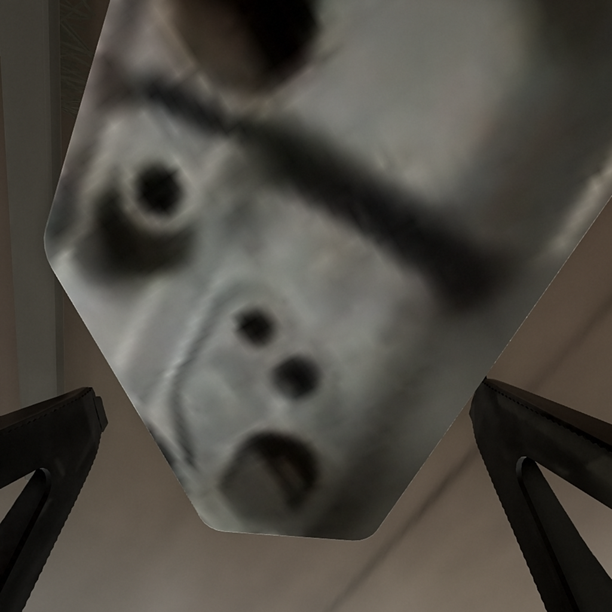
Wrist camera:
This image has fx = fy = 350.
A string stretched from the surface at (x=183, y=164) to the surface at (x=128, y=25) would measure 0.8 inches.
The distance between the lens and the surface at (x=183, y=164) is 2.3 inches.
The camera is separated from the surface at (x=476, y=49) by 2.1 inches.
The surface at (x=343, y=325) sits 2.7 inches from the camera.
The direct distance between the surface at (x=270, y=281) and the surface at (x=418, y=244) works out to 1.1 inches.
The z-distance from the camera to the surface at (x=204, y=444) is 3.0 inches.
